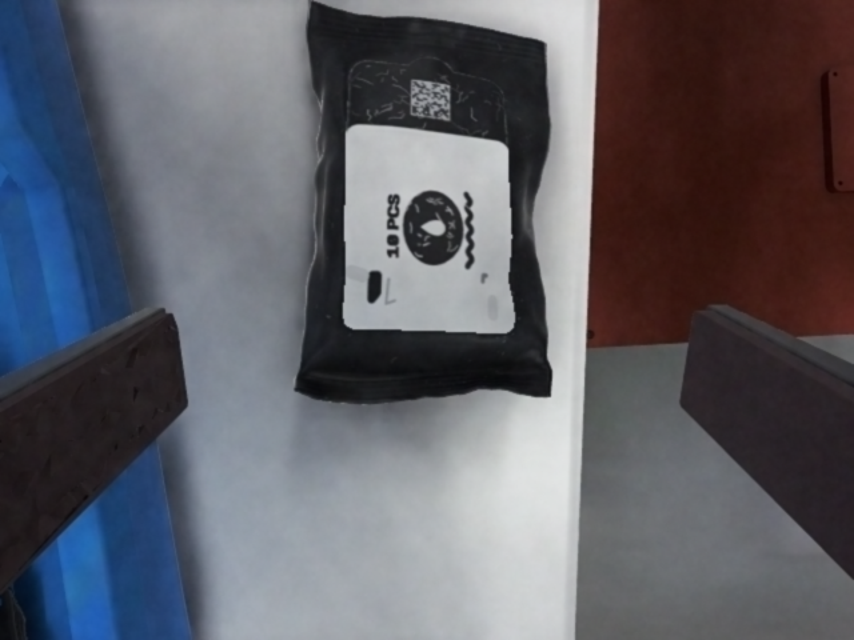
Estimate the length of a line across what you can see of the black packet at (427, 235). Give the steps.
True size ~ 13.1 cm
Edges: (422, 398), (435, 18)
Size in pixels = sqrt((435 - 422)**2 + (398 - 18)**2) = 380 px
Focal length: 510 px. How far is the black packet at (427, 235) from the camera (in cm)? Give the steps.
Distance from the camera = focal length * true size / size in pixels = 510 * 13.1 / 380 = 17.6 cm
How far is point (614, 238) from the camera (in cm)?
70.9
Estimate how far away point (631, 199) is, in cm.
70.9
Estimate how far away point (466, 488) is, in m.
0.198
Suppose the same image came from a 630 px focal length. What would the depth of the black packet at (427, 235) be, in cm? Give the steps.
Distance from the camera = focal length * true size / size in pixels = 630 * 13.1 / 380 = 21.7 cm
